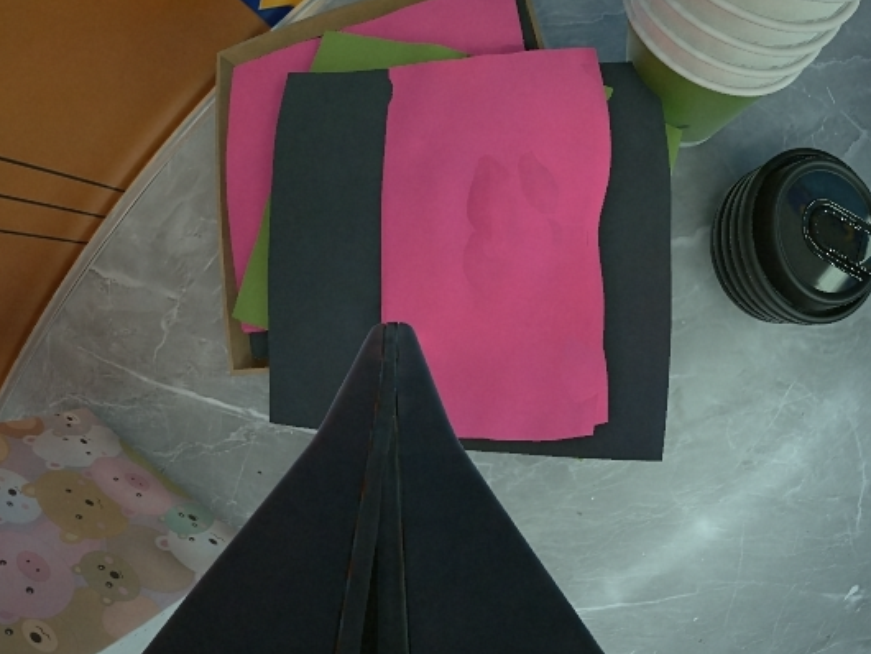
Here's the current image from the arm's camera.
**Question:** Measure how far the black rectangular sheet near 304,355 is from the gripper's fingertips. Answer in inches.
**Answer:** 6.5 in

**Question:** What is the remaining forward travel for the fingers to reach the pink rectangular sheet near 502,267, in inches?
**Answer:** 4.1 in

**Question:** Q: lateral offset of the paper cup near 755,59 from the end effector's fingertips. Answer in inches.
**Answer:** Right by 5.0 in

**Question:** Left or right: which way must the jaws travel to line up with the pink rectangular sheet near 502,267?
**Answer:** Right

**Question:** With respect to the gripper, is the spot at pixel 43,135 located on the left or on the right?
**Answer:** Left

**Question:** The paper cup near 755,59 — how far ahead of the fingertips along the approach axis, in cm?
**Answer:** 9.5 cm

